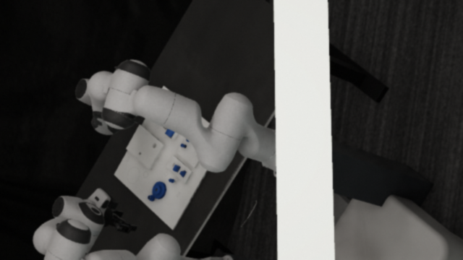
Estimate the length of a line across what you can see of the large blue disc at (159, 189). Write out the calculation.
True size ≈ 6.4 cm
Endpoints: (159, 181), (159, 199)
Apparent size = 199 - 181 = 18 px
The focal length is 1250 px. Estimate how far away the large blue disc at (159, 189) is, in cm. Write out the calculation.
Depth = focal length * true size / apparent size = 1250 * 6.4 / 18 = 444.4 cm
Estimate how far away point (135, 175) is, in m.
4.541
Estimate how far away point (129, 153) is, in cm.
458.6
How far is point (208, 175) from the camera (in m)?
4.320
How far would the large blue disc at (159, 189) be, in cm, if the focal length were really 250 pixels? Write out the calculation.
Depth = focal length * true size / apparent size = 250 * 6.4 / 18 = 88.9 cm
